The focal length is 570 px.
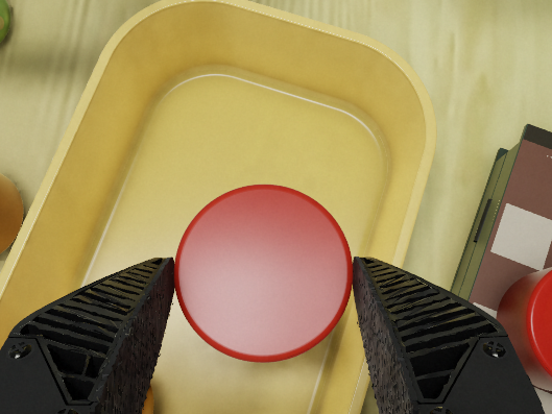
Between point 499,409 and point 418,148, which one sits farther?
point 418,148

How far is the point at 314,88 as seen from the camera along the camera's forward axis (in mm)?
321

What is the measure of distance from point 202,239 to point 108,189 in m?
0.151

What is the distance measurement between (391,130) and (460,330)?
19.0 cm

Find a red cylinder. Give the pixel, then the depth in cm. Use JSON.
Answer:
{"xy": [287, 279], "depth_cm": 17.0}

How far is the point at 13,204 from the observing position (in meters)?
0.301

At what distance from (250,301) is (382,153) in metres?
0.175

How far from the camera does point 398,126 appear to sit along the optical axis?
29.7cm

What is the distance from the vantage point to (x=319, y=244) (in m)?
0.173

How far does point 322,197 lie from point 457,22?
0.454 feet

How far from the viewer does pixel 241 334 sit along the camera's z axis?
0.167 m

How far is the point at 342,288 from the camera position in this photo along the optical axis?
17.0cm

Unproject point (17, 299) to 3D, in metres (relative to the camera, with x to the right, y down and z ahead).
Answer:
(-0.115, 0.041, 0.255)

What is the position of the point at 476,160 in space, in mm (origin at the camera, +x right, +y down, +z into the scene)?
(113, -27, 322)

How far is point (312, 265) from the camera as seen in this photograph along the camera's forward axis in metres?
0.171

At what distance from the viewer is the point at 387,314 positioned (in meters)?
0.135

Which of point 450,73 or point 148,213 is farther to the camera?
point 450,73

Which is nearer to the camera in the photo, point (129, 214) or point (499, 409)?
point (499, 409)
